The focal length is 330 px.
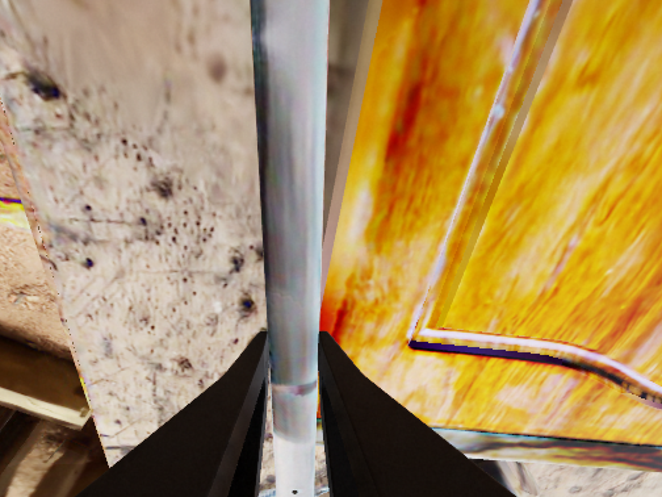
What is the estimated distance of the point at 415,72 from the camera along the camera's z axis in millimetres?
117

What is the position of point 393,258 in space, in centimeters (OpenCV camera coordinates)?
(2.6, 0.4, 14.9)

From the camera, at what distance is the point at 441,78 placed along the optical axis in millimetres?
119

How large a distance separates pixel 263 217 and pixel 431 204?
3.01 inches

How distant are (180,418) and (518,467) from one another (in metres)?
0.265

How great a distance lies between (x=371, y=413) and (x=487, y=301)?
12.0 centimetres

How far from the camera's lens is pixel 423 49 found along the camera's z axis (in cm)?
11.4

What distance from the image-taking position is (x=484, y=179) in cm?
14.1

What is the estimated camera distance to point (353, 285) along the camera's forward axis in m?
0.153

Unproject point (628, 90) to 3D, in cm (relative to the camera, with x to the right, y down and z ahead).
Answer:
(10.5, -5.7, 12.8)

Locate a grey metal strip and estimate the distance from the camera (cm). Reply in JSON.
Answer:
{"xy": [288, 236], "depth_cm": 9.3}

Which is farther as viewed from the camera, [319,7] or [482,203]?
[482,203]

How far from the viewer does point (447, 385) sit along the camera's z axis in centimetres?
18.7

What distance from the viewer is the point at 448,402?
0.193m

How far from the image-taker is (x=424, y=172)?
133mm

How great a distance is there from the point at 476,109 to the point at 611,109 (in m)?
0.050

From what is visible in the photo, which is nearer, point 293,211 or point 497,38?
point 293,211
